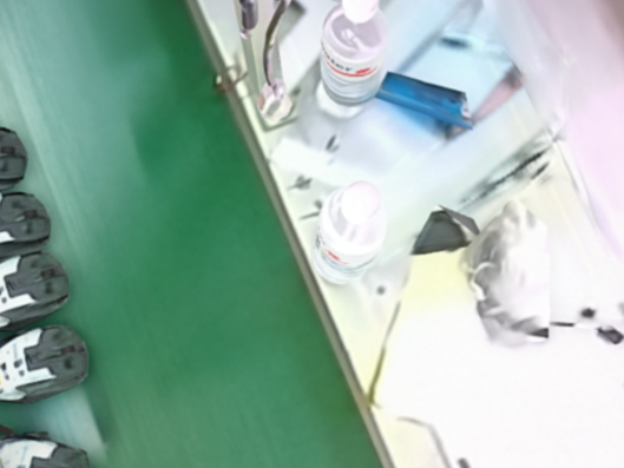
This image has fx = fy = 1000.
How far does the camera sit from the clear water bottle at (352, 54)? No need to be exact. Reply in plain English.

Relative to the camera, the clear water bottle at (352, 54) sits at a depth of 96 cm.

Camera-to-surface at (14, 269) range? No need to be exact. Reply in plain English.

The surface at (14, 269) sits 104 cm from the camera.

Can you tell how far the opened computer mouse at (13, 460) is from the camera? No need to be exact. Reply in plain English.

The opened computer mouse at (13, 460) sits 99 cm from the camera.

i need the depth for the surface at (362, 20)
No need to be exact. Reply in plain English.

The distance from the camera to the surface at (362, 20) is 91 cm.

